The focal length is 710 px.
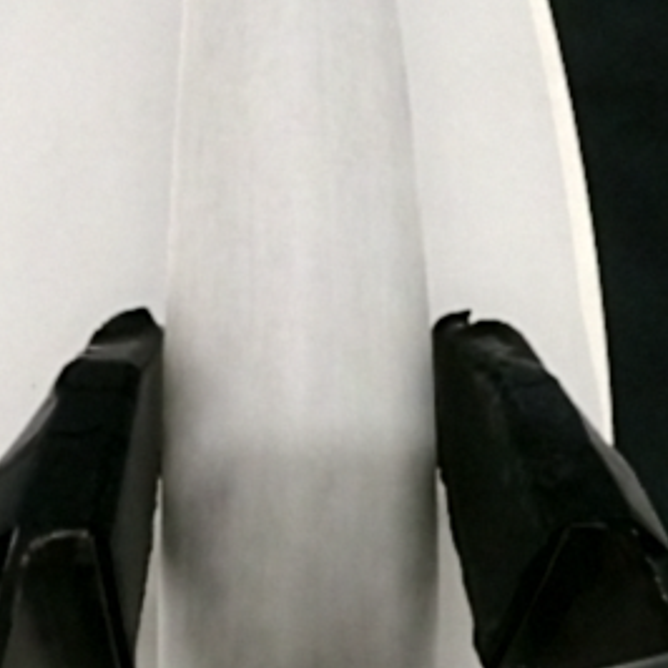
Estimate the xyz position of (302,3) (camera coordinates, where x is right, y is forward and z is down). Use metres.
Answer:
(-0.004, 0.091, -0.046)

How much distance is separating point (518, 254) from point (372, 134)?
0.073 m

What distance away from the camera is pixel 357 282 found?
8.6 cm

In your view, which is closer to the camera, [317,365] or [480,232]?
[317,365]

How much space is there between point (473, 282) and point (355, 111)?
0.070 metres

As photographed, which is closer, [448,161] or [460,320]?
[460,320]

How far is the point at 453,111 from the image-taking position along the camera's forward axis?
160 mm

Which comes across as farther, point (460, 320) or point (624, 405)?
point (624, 405)

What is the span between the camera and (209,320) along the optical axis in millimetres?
86

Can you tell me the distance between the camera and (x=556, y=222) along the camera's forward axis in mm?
157

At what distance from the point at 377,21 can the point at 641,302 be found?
13.7 centimetres

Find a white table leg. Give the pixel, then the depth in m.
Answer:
(355,551), 0.080 m

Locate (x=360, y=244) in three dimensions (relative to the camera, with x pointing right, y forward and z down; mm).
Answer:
(3, 87, -11)

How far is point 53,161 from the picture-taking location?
5.91 inches

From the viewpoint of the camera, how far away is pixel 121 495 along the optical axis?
0.204 ft

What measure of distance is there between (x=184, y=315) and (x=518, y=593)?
53 mm

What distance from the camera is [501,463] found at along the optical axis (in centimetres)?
7.6

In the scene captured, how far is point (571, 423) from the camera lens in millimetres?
73
